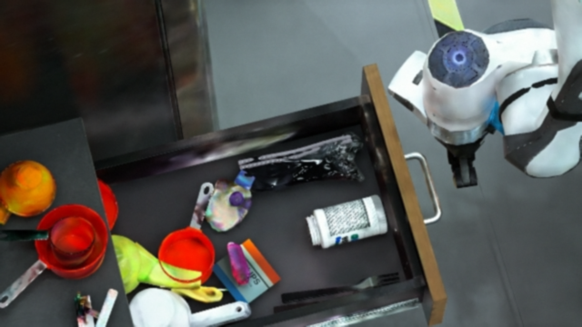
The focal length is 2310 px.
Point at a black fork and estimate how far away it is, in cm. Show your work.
Location: (362, 283)
Edges: (281, 300), (399, 277)
Apparent size = √((399 − 281)² + (300 − 277)²) = 120 px
Physical size ≈ 15.9 cm
Distance = focal length × physical size / apparent size = 2310 × 15.9 / 120 = 306.1 cm
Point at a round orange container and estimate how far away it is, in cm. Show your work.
Location: (34, 185)
Edges: (28, 161), (28, 217)
Apparent size = 217 − 161 = 56 px
Physical size ≈ 7.4 cm
Distance = focal length × physical size / apparent size = 2310 × 7.4 / 56 = 305.2 cm
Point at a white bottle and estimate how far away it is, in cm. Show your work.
Location: (336, 222)
Edges: (307, 232), (384, 213)
Apparent size = √((384 − 307)² + (232 − 213)²) = 79 px
Physical size ≈ 10.6 cm
Distance = focal length × physical size / apparent size = 2310 × 10.6 / 79 = 309.9 cm
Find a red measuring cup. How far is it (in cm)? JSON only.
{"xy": [201, 257], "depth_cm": 309.9}
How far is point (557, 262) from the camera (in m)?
3.85
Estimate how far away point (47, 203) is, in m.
2.97
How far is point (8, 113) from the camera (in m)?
2.96
